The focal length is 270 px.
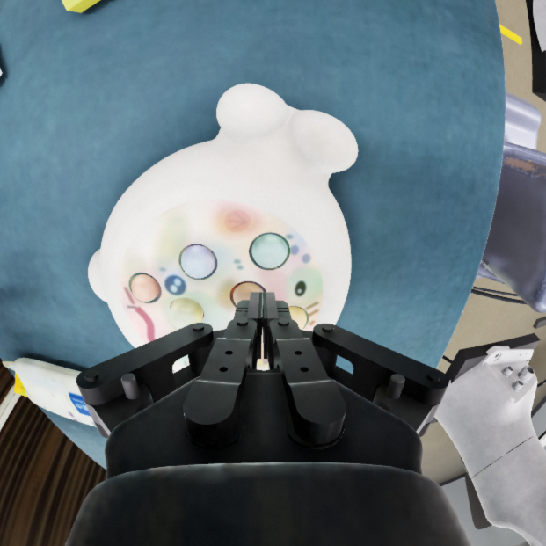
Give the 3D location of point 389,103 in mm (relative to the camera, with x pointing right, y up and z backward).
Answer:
(87, 125, -162)

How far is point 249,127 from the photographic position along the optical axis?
12.3cm

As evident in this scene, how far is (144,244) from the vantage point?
156mm

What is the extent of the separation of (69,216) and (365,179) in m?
0.25

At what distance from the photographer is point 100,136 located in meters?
0.16

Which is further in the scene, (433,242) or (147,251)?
(433,242)

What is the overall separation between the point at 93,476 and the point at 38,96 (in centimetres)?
108.6

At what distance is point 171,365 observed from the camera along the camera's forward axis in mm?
90

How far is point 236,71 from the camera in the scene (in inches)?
5.88

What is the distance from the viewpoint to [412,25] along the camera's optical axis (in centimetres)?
12.7

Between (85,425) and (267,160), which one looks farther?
(85,425)

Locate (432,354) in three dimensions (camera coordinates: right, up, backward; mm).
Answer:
(204, -104, -298)

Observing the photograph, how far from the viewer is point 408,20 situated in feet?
0.41

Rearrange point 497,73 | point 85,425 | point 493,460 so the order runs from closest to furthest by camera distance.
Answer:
point 497,73 → point 493,460 → point 85,425

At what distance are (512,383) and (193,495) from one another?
17.35 inches

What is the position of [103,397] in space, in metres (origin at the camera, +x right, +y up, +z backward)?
(-0.053, -0.039, -0.068)

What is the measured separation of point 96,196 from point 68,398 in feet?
0.82

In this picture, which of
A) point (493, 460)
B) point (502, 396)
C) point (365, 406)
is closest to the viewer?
point (365, 406)

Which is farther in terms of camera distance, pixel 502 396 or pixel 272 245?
pixel 502 396

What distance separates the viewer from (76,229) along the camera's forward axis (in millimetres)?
197

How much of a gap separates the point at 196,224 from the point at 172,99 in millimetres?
97

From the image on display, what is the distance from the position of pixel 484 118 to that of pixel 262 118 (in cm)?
20.5

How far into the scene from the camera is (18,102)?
130mm
